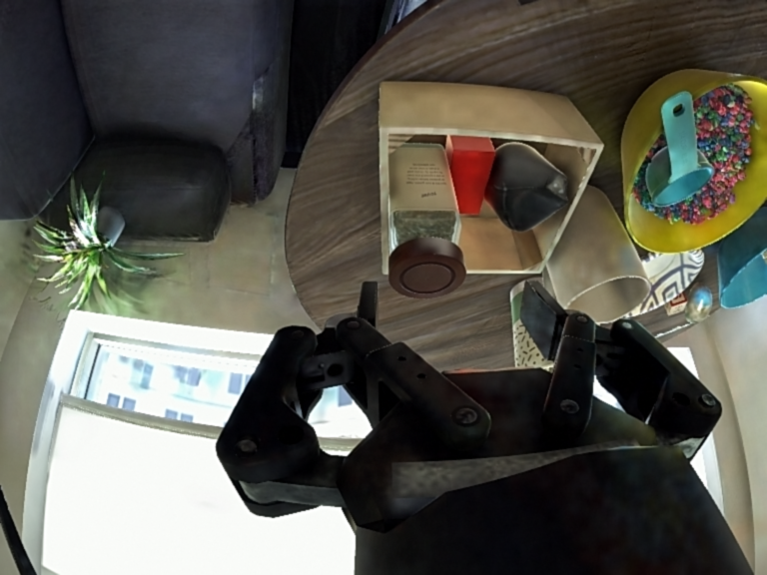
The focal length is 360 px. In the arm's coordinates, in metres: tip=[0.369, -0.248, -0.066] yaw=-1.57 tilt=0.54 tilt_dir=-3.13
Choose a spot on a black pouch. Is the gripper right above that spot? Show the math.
Black pouch: at (529, 197)
Going straight down, the gripper lands at: (445, 257)
Gap right in the picture ≈ 0.066 m
Gap up in the picture ≈ -0.005 m (as if seen from straight overhead; perspective puts the point's pixel above the landing spot)
Picture right, in the arm's axes = (cos(yaw), sin(yaw)) = (cos(-1.57), sin(-1.57)) = (0.001, -1.000)
Picture up, in the arm's axes = (-sin(yaw), cos(yaw)) = (1.000, 0.001)
Move = gap right · picture right + gap up · picture up = 0.066 · (0.001, -1.000) + (-0.005) · (1.000, 0.001) = (-0.005, -0.066) m
Target = tip + move = (0.369, -0.248) + (-0.005, -0.066) = (0.364, -0.314) m
Distance to move = √((-0.005)² + (-0.066)²) = 0.066 m
Lined up (within 0.02 m)? 0.066 ≥ 0.02, so no
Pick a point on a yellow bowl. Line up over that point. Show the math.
Yellow bowl: at (675, 240)
Going straight down, the gripper lands at: (445, 257)
Gap right in the picture ≈ 0.228 m
Gap up in the picture ≈ -0.036 m (as if seen from straight overhead; perspective puts the point's pixel above the landing spot)
Picture right, in the arm's axes = (cos(yaw), sin(yaw)) = (cos(-1.57), sin(-1.57)) = (0.001, -1.000)
Picture up, in the arm's axes = (-sin(yaw), cos(yaw)) = (1.000, 0.001)
Move = gap right · picture right + gap up · picture up = 0.228 · (0.001, -1.000) + (-0.036) · (1.000, 0.001) = (-0.036, -0.228) m
Target = tip + move = (0.369, -0.248) + (-0.036, -0.228) = (0.333, -0.476) m
Distance to move = √((-0.036)² + (-0.228)²) = 0.231 m
Lined up before the move (within 0.02 m)? 0.231 ≥ 0.02, so no
